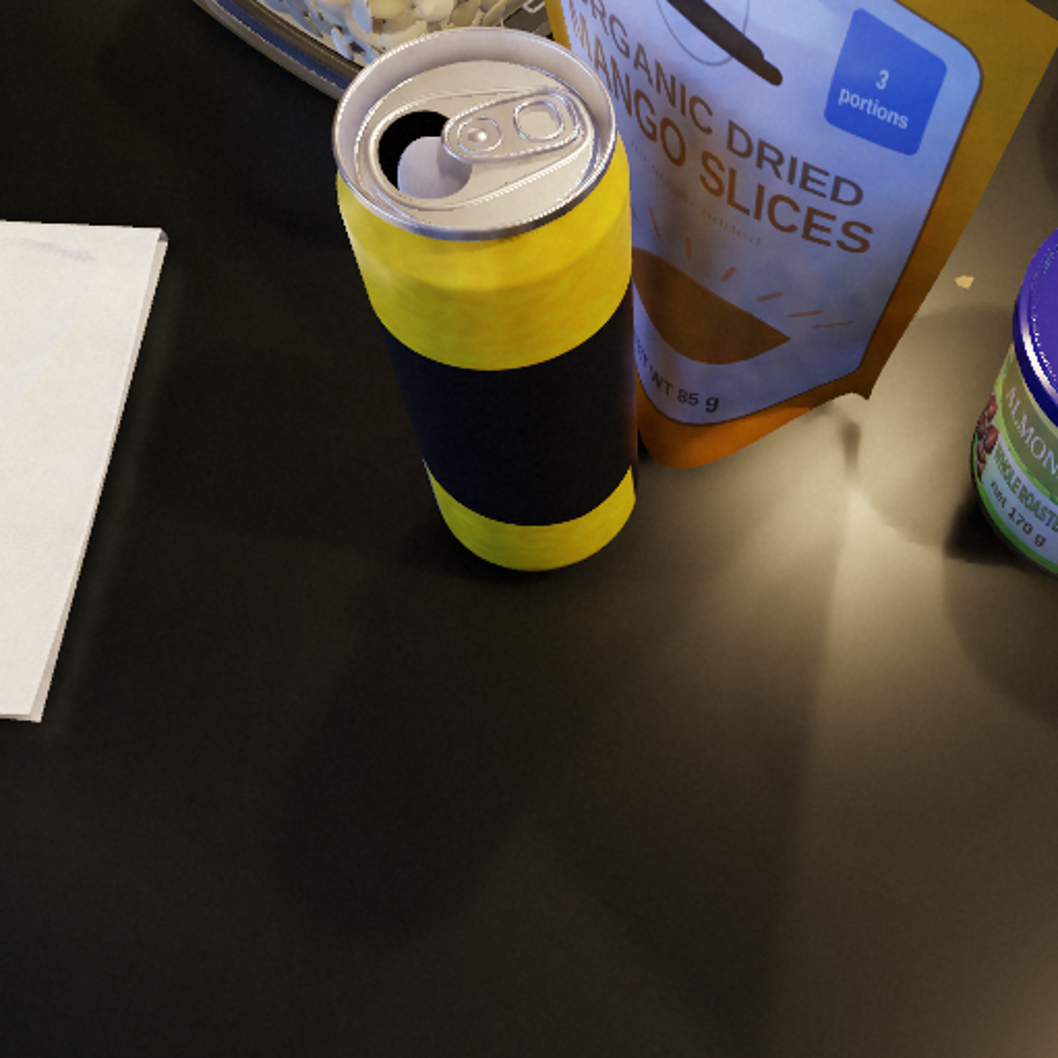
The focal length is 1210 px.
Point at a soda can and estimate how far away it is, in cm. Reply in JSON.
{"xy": [518, 431], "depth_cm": 26.8}
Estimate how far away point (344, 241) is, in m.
0.398
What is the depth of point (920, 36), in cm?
20.2
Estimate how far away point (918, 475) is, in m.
0.362
